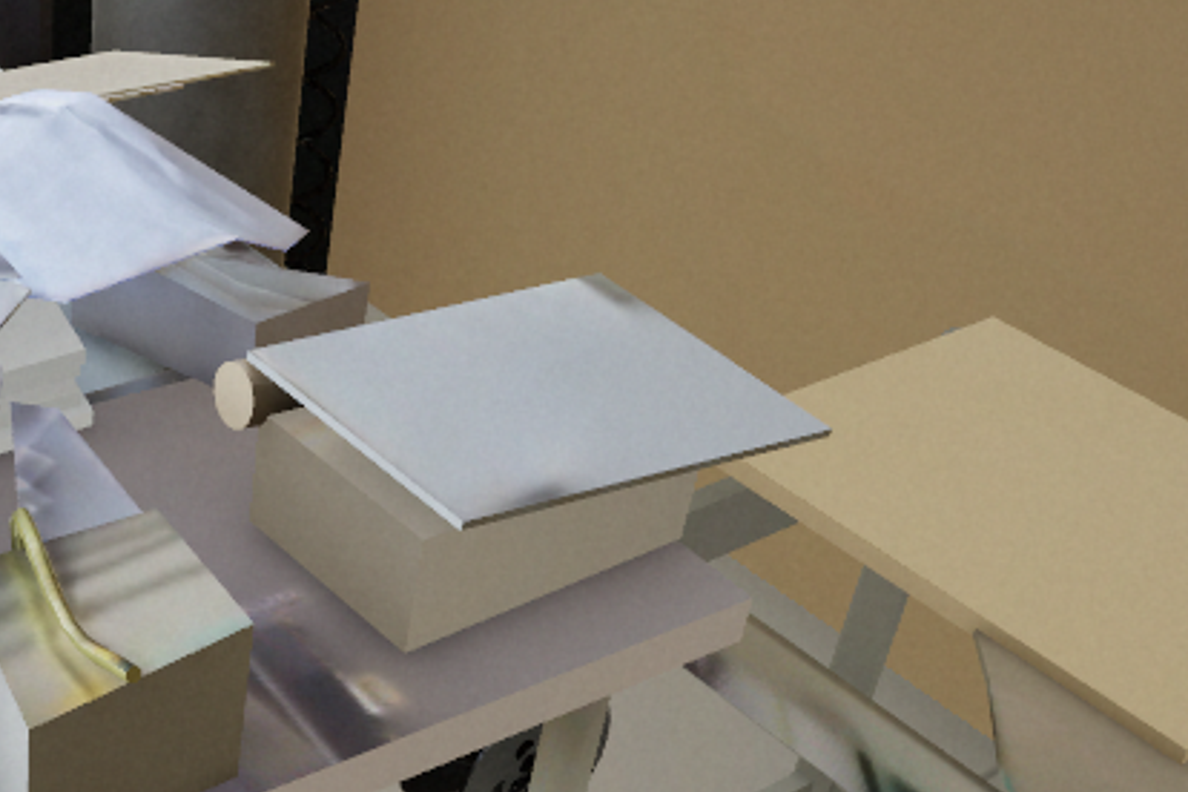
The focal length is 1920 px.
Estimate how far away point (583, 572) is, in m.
0.634
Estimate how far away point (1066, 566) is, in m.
1.073
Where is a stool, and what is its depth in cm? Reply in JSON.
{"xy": [959, 463], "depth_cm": 115.1}
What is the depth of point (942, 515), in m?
1.101
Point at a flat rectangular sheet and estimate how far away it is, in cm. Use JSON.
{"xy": [520, 472], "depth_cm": 57.6}
